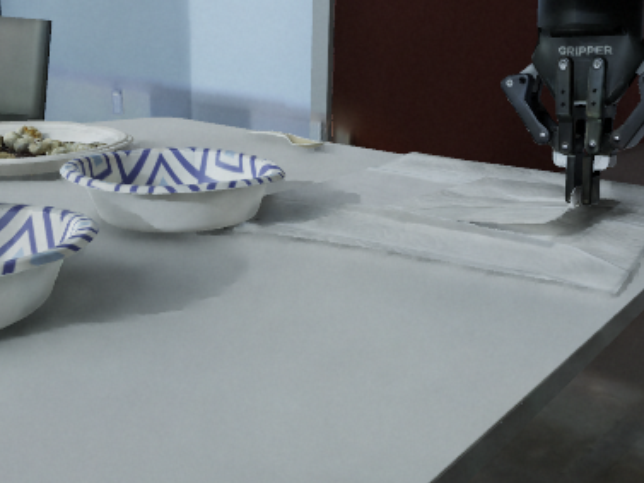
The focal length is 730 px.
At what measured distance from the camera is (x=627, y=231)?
51.6 cm

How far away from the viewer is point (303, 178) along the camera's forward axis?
2.225ft

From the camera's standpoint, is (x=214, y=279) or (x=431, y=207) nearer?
(x=214, y=279)

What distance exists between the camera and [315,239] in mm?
488

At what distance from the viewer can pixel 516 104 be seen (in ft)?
1.76

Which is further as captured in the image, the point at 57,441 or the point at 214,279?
the point at 214,279

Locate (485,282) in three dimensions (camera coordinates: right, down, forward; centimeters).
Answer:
(9.4, 2.4, 41.2)

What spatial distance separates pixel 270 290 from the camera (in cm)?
39.5

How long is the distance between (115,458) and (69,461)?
0.045 ft

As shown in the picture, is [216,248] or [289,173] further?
[289,173]

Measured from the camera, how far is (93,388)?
0.959 feet

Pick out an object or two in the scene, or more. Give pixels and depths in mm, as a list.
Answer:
- larger paper towel [610, 261]: 435 mm

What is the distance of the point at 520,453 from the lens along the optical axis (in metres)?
1.55

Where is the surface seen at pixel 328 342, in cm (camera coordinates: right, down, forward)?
(0.4, 4.5, 33.3)

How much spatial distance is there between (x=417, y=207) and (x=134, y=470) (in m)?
0.36

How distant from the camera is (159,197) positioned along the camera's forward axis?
0.47 meters

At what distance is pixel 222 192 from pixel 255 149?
1.157 ft

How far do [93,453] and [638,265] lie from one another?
0.34 metres
